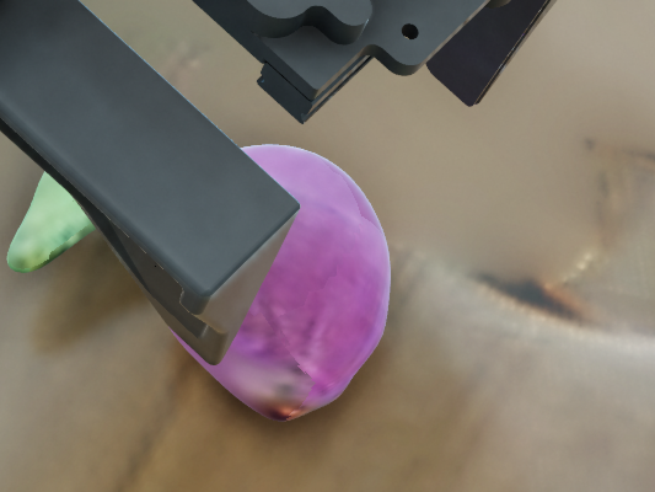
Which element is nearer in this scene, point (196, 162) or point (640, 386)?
point (196, 162)

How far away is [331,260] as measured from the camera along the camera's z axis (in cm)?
35.3

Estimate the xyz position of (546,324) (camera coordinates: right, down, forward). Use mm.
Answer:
(47, 17, 396)

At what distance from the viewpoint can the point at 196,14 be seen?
1.458ft

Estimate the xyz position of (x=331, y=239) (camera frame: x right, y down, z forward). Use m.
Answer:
(0.001, -0.001, 0.354)

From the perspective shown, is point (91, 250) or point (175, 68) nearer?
point (91, 250)

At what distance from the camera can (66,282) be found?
0.40 meters

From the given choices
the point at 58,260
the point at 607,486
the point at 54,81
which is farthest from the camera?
the point at 58,260

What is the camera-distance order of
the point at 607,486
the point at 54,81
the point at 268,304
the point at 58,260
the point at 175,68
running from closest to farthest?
the point at 54,81, the point at 268,304, the point at 607,486, the point at 58,260, the point at 175,68

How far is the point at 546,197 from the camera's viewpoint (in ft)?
1.36

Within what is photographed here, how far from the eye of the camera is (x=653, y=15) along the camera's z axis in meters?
0.45

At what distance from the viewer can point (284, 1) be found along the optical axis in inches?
9.75

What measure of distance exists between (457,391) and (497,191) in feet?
0.17

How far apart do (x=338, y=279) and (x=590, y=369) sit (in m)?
0.07

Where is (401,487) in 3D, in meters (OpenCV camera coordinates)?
(0.015, 0.049, 0.375)

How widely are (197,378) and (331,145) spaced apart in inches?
2.65

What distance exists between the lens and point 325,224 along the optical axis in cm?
35.5

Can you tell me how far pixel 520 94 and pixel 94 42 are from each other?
18.4 cm

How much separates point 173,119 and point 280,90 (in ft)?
0.06

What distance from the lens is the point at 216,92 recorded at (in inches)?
16.97

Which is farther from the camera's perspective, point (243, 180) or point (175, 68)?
point (175, 68)

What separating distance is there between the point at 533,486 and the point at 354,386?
0.04 meters

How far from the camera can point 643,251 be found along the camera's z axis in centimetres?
40.7
